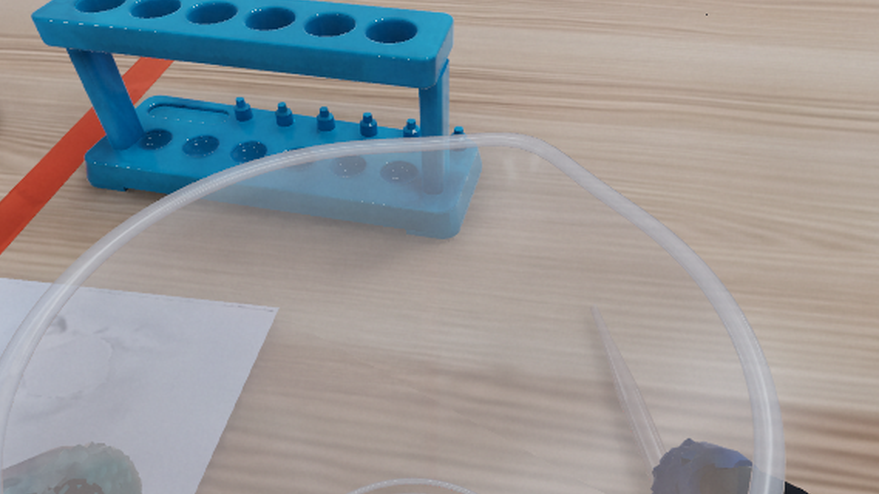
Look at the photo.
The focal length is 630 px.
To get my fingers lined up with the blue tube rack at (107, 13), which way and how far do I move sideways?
left by 11.4 cm
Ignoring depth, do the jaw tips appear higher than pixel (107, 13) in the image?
no
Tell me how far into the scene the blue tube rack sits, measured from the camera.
22.3 cm
